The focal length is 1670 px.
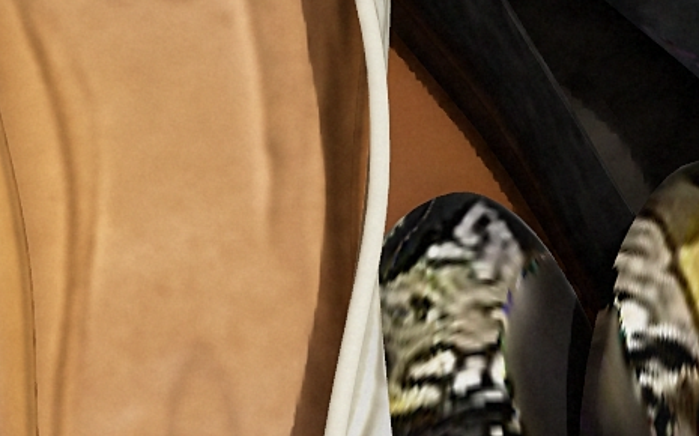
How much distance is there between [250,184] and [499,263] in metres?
0.137

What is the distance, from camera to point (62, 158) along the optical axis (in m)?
0.323

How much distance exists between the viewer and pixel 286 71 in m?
0.337

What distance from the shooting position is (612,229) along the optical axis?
1.466ft

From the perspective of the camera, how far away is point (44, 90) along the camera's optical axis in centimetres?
33.2

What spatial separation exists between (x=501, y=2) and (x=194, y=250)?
0.156 metres

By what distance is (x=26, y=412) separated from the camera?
0.957 feet

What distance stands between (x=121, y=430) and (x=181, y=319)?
0.024m

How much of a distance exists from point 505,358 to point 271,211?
12.5cm

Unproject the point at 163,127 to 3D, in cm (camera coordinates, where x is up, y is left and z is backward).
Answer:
(1.8, 3.7, -32.8)

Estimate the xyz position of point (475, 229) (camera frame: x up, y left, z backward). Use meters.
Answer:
(-0.003, -0.033, -0.450)

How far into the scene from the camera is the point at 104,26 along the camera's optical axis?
0.340 metres

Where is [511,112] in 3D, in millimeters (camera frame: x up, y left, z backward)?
(28, -43, -455)

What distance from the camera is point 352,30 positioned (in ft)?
1.123

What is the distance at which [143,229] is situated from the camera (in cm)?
31.5

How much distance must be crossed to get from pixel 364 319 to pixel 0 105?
0.103m

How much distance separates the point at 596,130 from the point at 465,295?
0.237 feet

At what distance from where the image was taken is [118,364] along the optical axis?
0.986 ft
